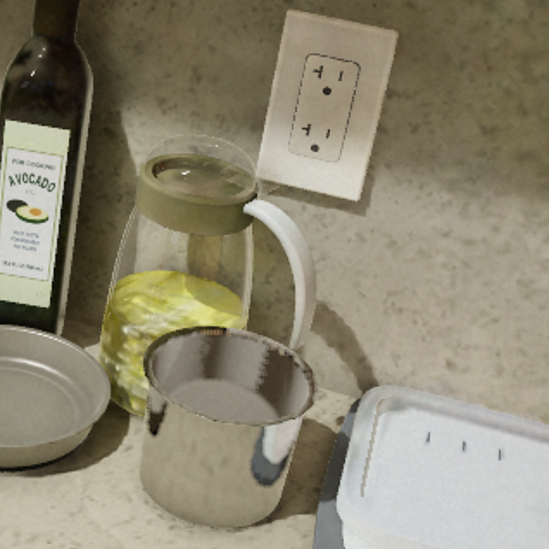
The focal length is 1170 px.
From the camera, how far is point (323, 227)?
0.787 metres

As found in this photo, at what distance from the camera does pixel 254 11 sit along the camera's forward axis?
2.409 feet

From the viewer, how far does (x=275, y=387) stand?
72.4cm

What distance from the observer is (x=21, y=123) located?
2.362 ft

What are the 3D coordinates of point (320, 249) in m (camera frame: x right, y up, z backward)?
(0.030, 0.017, -0.794)

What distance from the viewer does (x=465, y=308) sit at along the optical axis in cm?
79.2

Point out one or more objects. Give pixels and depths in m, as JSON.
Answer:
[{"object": "steel cup", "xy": [221, 401], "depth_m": 0.742}, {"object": "dark bottle", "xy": [28, 106], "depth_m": 0.715}, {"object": "shallow metal dish", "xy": [40, 399], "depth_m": 0.750}]

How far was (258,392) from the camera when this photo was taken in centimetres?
73.3

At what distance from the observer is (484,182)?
754mm

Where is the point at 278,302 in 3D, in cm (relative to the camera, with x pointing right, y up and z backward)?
(0.3, -1.9, -81.6)

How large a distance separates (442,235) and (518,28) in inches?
5.58

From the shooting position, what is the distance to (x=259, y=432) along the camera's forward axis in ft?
2.130
